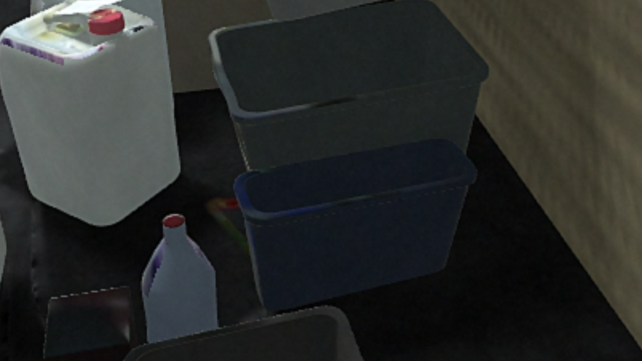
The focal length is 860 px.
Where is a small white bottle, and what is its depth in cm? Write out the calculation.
Location: (190, 302)
Edge pixels: (142, 279), (215, 276)
Size in the image = sqrt((215 - 142)^2 + (279 - 276)^2) = 73 px
Physical size ≈ 11.5 cm
Depth = focal length * physical size / size in the image = 860 * 11.5 / 73 = 135.5 cm
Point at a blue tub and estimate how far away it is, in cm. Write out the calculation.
Location: (424, 186)
Edge pixels: (249, 244), (466, 195)
Size in the image = sqrt((466 - 249)^2 + (244 - 195)^2) = 222 px
Physical size ≈ 39.7 cm
Depth = focal length * physical size / size in the image = 860 * 39.7 / 222 = 153.8 cm
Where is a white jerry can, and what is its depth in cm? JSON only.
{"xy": [48, 74], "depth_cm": 157.2}
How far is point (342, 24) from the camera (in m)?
1.882
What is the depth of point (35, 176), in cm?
174.3
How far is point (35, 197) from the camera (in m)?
1.782
